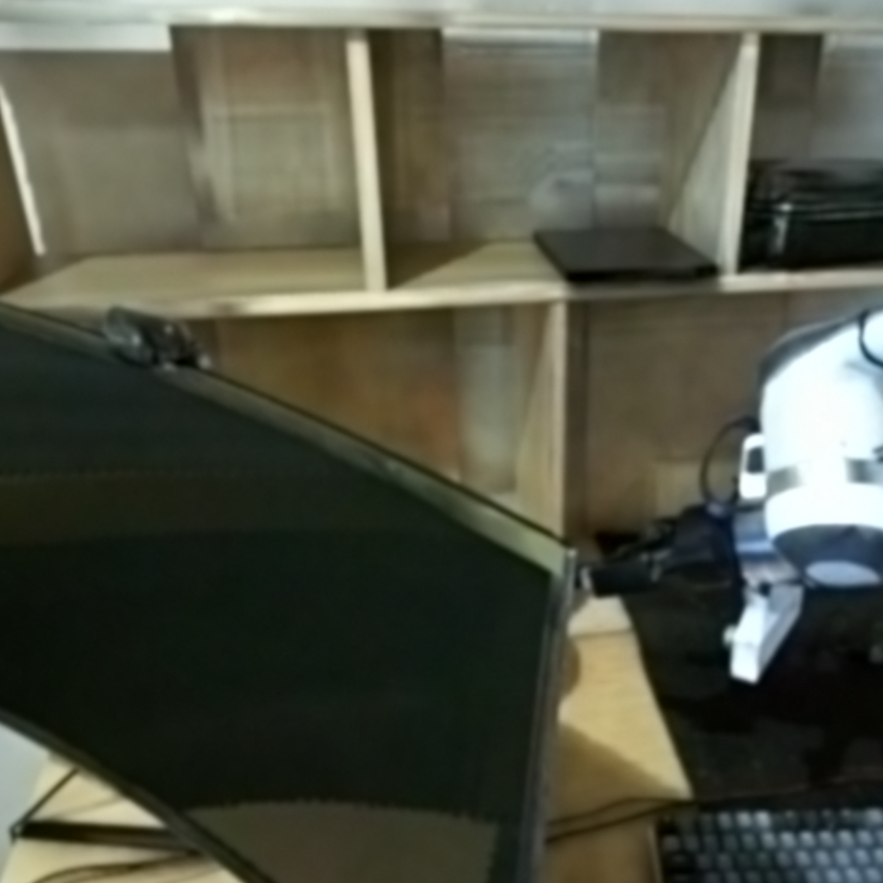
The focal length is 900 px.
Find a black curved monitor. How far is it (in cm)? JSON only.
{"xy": [39, 502], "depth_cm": 72.9}
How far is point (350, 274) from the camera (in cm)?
101.1
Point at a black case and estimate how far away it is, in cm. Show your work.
Pixel: (835, 198)
Opposite edges: (833, 157), (835, 266)
Size in the image = sqrt((835 - 833)^2 + (266 - 157)^2) = 109 px
True size: about 13.4 cm
Depth = focal length * true size / size in the image = 900 * 13.4 / 109 = 110.6 cm
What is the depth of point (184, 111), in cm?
104.4
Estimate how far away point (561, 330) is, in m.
1.013
